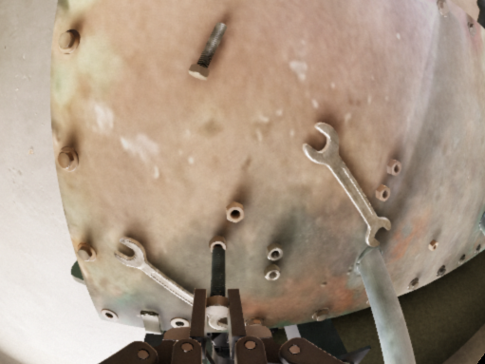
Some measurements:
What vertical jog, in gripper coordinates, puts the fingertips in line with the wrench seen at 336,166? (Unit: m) It's 0.068 m up.
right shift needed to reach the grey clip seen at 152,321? nope
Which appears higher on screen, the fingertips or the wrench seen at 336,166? In the image, the wrench seen at 336,166 appears higher than the fingertips.
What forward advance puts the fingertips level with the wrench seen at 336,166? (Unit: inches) The wrench seen at 336,166: 2.8 in.
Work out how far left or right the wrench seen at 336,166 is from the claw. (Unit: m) 0.104 m right, roughly.
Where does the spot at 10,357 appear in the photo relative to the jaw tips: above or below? In the photo, the spot at 10,357 is below the jaw tips.
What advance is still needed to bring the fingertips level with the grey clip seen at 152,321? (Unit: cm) The grey clip seen at 152,321 is 8.7 cm ahead.
